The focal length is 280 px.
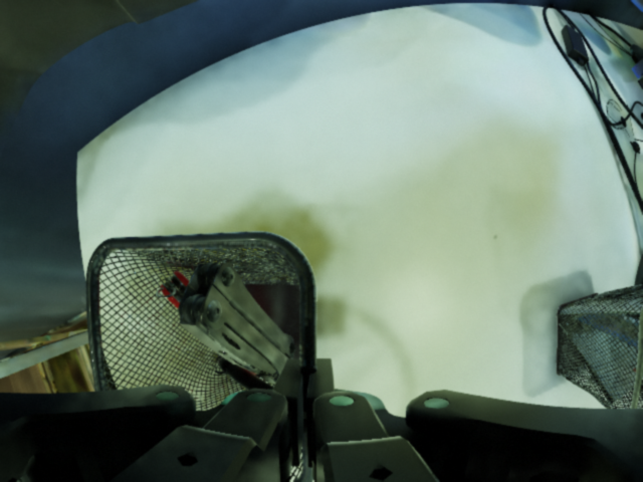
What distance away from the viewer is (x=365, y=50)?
0.233 meters

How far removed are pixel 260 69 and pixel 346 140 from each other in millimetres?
120

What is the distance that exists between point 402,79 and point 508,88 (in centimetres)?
12.1

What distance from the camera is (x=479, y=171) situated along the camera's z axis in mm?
206

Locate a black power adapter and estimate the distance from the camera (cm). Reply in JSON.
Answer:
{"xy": [571, 45], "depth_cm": 20.6}

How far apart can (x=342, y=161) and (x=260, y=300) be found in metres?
0.123

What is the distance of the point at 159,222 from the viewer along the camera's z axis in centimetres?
22.0

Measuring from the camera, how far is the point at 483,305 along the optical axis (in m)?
0.189

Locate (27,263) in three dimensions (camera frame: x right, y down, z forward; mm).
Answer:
(-656, 50, 374)

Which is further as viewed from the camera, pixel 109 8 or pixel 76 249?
pixel 76 249

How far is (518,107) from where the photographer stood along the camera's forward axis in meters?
0.212

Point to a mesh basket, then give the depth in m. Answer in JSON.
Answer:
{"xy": [298, 300], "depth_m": 0.186}

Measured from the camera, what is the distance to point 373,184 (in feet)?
0.690

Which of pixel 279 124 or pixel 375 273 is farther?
pixel 279 124

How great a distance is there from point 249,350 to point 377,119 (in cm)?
19.9

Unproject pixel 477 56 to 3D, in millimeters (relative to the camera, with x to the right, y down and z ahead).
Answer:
(170, -201, 225)

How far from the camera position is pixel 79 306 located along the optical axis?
80.8 centimetres

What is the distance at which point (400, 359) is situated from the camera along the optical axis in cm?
18.9

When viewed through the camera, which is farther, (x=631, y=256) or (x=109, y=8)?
(x=631, y=256)
